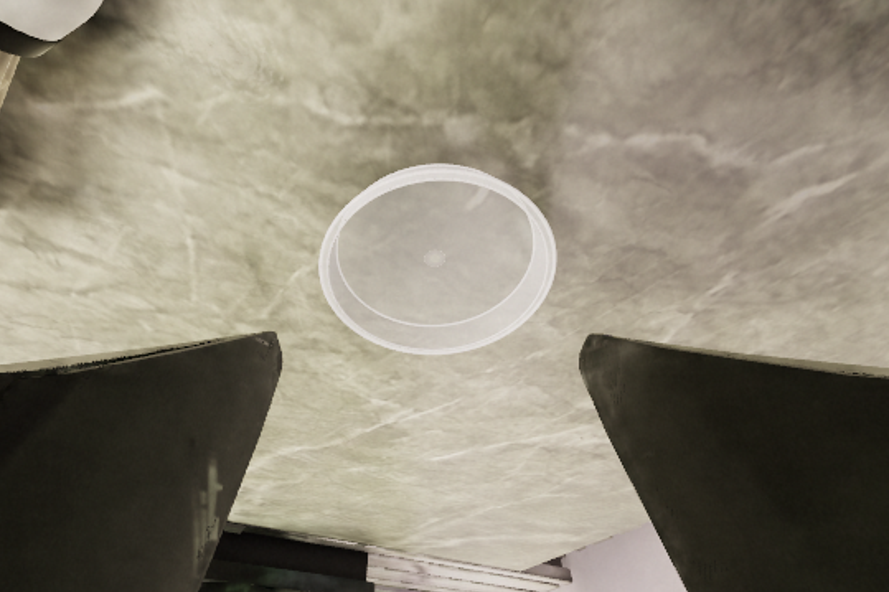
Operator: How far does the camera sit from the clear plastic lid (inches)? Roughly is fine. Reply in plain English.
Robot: Close to 4 inches.
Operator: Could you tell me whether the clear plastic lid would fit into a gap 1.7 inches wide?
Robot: No
